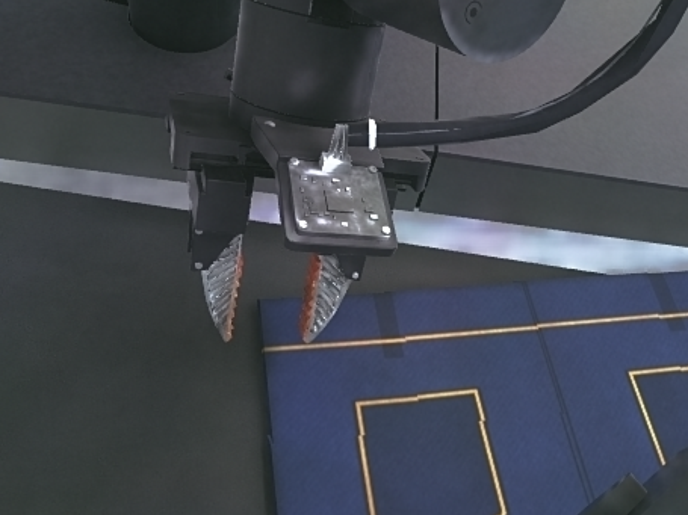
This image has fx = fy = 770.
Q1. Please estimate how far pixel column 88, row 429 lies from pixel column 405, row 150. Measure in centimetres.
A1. ~19.0 cm

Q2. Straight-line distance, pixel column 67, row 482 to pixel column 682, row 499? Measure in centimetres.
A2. ~27.9 cm

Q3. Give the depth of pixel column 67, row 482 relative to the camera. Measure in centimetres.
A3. ~34.1 cm

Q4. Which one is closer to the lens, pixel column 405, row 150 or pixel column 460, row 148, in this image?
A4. pixel column 405, row 150

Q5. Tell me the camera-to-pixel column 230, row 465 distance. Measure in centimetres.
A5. ~35.3 cm

